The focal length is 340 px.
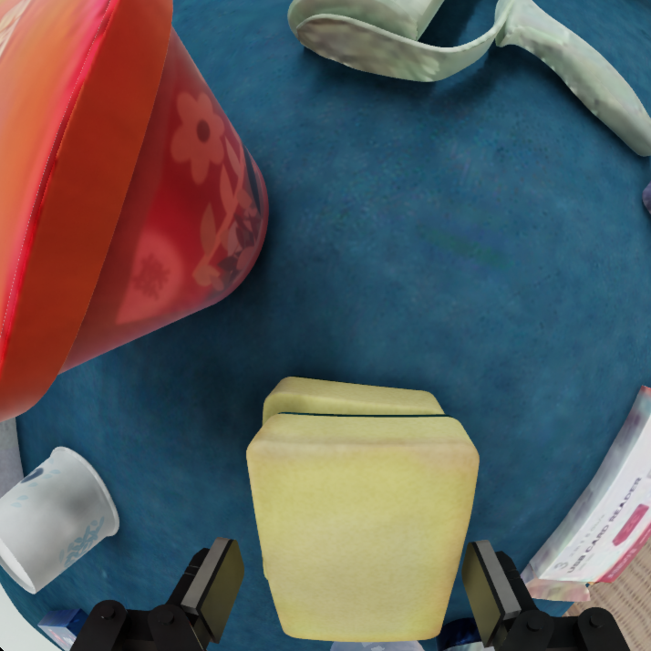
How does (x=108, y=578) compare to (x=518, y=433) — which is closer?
(x=518, y=433)

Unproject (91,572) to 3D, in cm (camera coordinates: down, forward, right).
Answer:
(22.5, 20.0, -22.4)

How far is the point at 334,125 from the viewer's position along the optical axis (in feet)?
0.44

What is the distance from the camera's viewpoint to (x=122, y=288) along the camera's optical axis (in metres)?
0.06

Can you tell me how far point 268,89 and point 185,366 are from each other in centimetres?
14.0

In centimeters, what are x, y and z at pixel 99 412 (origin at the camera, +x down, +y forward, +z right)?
(5.2, 16.8, -13.7)

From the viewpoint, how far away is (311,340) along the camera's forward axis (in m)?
0.15

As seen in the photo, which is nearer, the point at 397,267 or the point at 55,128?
the point at 55,128

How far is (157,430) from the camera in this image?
0.534 feet

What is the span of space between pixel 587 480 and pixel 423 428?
0.14m

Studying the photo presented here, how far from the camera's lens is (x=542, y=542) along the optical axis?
0.15 meters

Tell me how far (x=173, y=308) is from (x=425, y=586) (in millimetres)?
130

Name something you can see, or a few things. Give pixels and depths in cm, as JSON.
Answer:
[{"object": "white paper cup", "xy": [56, 522], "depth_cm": 12.9}, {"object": "yellow sponge", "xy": [336, 496], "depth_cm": 9.4}, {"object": "green lint roller", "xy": [374, 22], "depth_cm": 9.2}]

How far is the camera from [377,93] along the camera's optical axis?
0.421 feet

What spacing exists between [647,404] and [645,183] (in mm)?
124

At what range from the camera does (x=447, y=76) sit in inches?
4.43

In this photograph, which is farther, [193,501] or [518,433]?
[193,501]

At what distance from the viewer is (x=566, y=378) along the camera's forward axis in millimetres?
133
